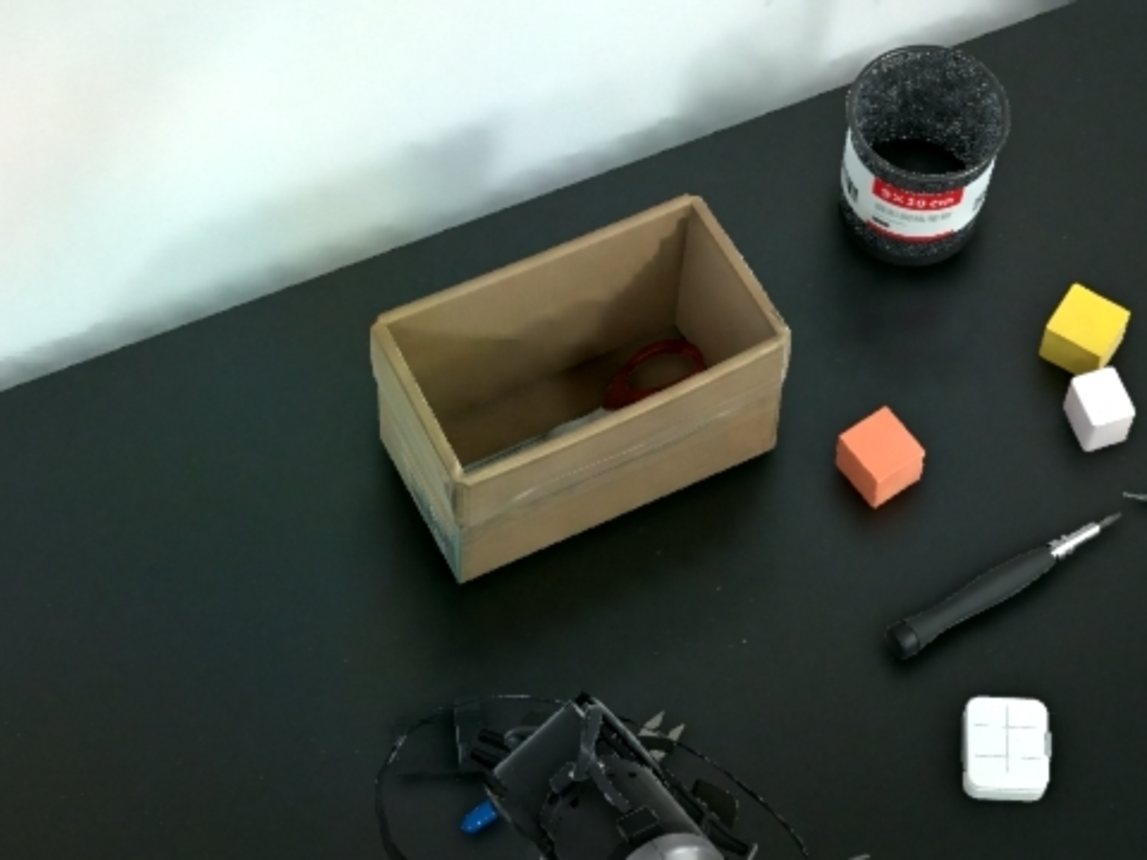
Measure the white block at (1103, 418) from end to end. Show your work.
Physical size: about 4.4 cm
Edges: (1083, 375), (1115, 444)
Apparent size = sqrt((1115 - 1083)^2 + (444 - 375)^2) = 76 px
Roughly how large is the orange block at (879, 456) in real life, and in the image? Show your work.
Physical size: about 4.5 cm
Edges: (858, 423), (901, 489)
Apparent size = sqrt((901 - 858)^2 + (489 - 423)^2) = 79 px
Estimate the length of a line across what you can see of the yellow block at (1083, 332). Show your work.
Physical size: about 4.4 cm
Edges: (1065, 367), (1102, 298)
Apparent size = sqrt((1102 - 1065)^2 + (367 - 298)^2) = 78 px
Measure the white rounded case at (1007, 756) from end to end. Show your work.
Physical size: about 5.5 cm
Edges: (1007, 697), (1007, 800)
Apparent size = 800 - 697 = 103 px
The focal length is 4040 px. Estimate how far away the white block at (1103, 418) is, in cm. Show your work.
Depth = focal length * physical size / apparent size = 4040 * 4.4 / 76 = 233.9 cm
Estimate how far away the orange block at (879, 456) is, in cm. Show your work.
Depth = focal length * physical size / apparent size = 4040 * 4.5 / 79 = 230.1 cm
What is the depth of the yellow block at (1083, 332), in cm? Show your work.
Depth = focal length * physical size / apparent size = 4040 * 4.4 / 78 = 227.9 cm
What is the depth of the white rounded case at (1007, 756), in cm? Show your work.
Depth = focal length * physical size / apparent size = 4040 * 5.5 / 103 = 215.7 cm
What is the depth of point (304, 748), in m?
2.153
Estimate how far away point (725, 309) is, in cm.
218.3
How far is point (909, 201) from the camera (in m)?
2.231
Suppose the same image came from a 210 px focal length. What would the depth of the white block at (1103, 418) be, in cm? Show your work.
Depth = focal length * physical size / apparent size = 210 * 4.4 / 76 = 12.2 cm
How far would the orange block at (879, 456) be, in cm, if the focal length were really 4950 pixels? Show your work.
Depth = focal length * physical size / apparent size = 4950 * 4.5 / 79 = 282.0 cm
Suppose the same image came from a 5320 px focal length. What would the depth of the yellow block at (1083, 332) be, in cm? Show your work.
Depth = focal length * physical size / apparent size = 5320 * 4.4 / 78 = 300.1 cm
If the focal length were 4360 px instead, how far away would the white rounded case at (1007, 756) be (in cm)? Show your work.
Depth = focal length * physical size / apparent size = 4360 * 5.5 / 103 = 232.8 cm
